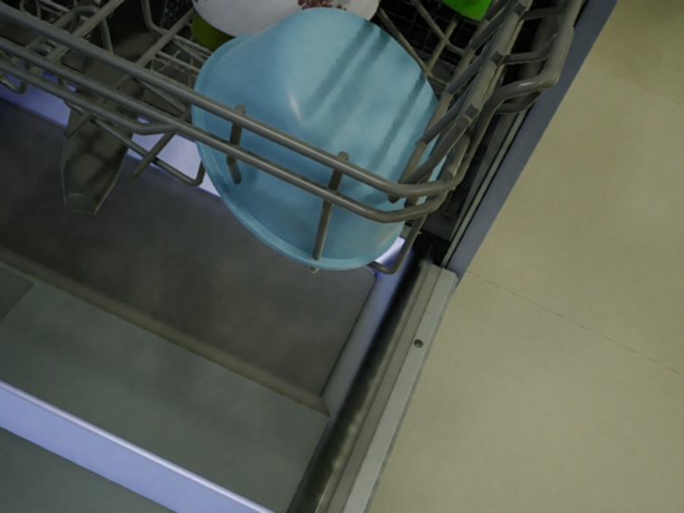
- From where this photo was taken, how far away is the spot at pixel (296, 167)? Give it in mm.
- Around 314 millimeters
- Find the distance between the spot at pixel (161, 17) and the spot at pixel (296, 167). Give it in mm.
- Around 230 millimeters
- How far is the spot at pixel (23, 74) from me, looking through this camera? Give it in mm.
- Around 302 millimeters
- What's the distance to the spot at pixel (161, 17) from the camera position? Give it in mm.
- Around 496 millimeters
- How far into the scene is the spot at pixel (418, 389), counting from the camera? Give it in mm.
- Around 944 millimeters
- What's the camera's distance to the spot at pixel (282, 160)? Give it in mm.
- Around 314 millimeters
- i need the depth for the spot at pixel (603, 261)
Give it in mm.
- Around 1157 millimeters
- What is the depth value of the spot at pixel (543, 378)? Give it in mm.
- Around 999 millimeters
